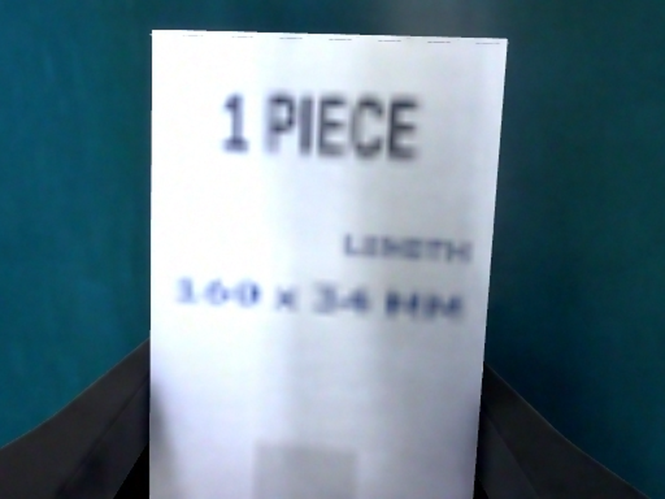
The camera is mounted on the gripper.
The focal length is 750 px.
Question: Please verify whether the lens is less than 0.2 m from the white carton at pixel (392, 183).
Answer: yes

Question: Find the depth of the spot at (537, 152).
Answer: 0.140 m

Question: depth from camera for the spot at (435, 161)
Answer: 0.086 m

